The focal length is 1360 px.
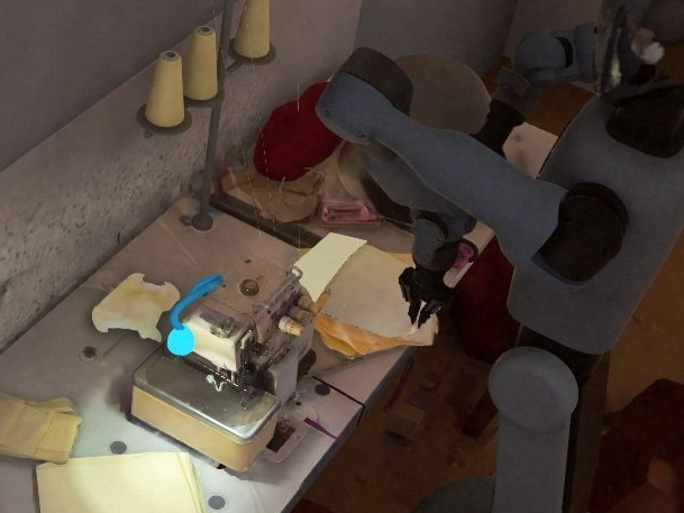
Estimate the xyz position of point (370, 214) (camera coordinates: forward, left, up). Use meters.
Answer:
(2.638, -0.054, 0.080)

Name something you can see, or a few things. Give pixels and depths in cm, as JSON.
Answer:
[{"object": "overlock sewing machine", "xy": [234, 351], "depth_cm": 205.2}, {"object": "thread cone", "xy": [169, 69], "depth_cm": 213.6}]

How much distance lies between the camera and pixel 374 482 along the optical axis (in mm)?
3055

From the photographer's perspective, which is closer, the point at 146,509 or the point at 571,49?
the point at 146,509

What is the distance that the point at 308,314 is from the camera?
214.3 cm

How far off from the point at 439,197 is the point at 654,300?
1866mm

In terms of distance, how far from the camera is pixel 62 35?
2.027 meters

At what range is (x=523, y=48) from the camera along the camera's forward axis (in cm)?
239.2

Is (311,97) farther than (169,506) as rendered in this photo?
Yes

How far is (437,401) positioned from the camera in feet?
10.747

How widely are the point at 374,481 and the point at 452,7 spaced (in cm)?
140.6

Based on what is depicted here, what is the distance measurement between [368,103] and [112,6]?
0.562 m

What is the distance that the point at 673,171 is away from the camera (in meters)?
1.867

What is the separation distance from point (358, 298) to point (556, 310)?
1.466ft

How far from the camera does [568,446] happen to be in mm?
2232

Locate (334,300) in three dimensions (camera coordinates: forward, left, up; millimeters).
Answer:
(2401, 14, -77)

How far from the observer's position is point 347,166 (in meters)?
2.687
